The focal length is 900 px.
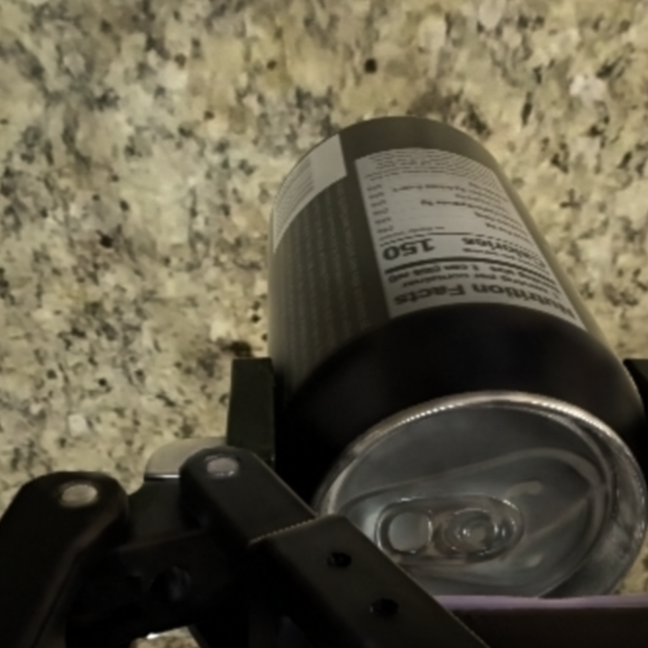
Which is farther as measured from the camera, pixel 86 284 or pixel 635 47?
pixel 86 284

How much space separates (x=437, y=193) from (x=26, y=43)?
19.0 centimetres

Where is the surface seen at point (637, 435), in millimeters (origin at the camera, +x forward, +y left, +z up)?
(143, -50, -18)

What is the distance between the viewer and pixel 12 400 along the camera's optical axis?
367 mm

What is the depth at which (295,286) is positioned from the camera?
173 millimetres

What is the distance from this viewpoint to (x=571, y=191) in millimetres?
338

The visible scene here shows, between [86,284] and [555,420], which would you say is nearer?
[555,420]

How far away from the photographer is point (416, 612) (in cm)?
8.8

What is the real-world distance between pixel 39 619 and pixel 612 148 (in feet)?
0.953

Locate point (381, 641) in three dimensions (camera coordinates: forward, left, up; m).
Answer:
(0.084, -0.005, -0.030)

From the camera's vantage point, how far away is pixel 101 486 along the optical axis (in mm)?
115

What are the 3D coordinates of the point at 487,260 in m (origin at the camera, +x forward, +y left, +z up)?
(0.152, -0.028, 0.011)

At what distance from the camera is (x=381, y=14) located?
12.10 inches

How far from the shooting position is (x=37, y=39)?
306 millimetres

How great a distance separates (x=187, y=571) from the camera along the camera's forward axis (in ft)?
0.386

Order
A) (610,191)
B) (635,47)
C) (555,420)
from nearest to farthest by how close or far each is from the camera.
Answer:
(555,420), (635,47), (610,191)

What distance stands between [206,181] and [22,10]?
0.082 meters

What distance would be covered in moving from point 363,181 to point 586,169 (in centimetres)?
17.3

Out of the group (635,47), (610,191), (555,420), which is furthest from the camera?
(610,191)

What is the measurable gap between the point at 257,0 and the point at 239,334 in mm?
125

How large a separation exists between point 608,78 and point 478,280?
0.206 meters

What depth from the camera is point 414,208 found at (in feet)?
0.561
